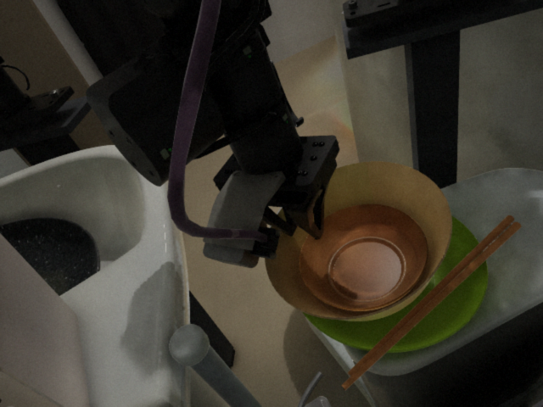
camera range to the point at [13, 386]: 6.8in.
camera range to the chopstick near [412, 322]: 12.7in.
camera range to the small brown bowl near [347, 252]: 16.2in.
camera range to the point at [439, 103]: 20.0in.
camera range to the point at [160, 404]: 8.4in.
camera range to the point at [15, 220]: 19.7in.
the wooden chopsticks near [494, 233] vs the rod near [215, 373] closest: The rod.
depth reading for the point at [148, 356]: 9.2in.
